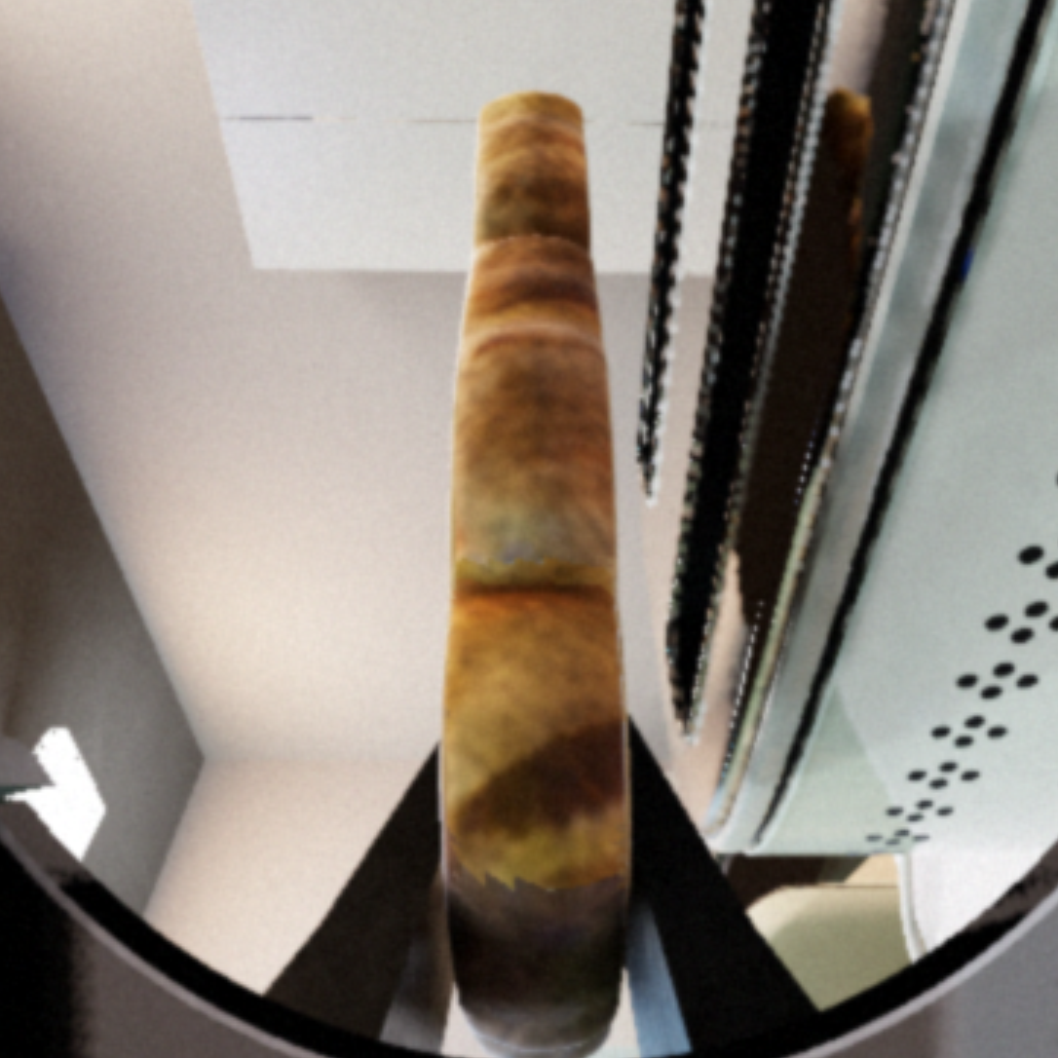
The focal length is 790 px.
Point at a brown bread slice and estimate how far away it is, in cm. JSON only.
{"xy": [550, 951], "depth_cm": 8.5}
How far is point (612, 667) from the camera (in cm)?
8.7
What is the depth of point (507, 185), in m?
0.13
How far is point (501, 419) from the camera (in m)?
0.10
